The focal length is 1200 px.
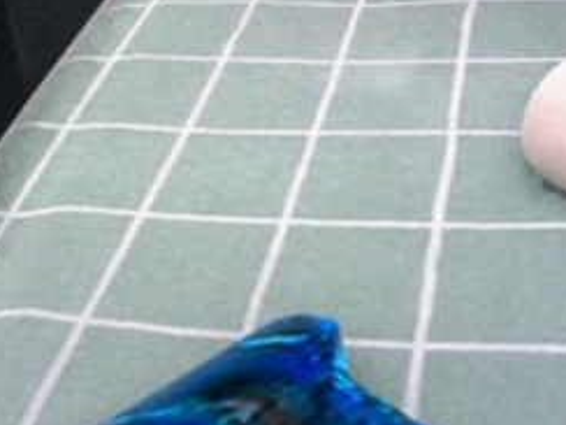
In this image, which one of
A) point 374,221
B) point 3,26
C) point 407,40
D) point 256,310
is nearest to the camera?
point 256,310

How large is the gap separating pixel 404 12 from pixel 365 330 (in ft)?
0.589

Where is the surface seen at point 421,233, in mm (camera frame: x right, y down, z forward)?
(34, 5, 301)

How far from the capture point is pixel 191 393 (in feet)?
0.765

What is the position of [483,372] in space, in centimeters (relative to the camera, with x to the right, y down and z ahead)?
(4.2, 3.3, 25.4)

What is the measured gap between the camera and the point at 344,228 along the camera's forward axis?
30.7 cm

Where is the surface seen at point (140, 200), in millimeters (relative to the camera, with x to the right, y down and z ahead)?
(-39, -3, 325)

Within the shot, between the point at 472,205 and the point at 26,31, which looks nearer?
the point at 472,205

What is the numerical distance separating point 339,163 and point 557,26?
4.21 inches

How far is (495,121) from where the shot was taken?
34.6 centimetres

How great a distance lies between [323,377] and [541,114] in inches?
4.64

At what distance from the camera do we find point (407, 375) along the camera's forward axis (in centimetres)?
25.6

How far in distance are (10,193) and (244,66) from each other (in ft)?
0.314

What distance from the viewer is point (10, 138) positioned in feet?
1.200

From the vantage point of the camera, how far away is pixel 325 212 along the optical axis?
0.314m

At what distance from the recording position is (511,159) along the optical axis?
327 mm

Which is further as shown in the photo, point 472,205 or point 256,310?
point 472,205

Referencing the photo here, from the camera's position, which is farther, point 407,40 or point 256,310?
point 407,40

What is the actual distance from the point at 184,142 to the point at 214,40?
0.070m

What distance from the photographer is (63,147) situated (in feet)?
1.167

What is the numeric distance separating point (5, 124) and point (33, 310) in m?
0.371

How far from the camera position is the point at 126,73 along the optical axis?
15.49 inches

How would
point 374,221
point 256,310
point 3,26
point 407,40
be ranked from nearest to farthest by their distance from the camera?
1. point 256,310
2. point 374,221
3. point 407,40
4. point 3,26
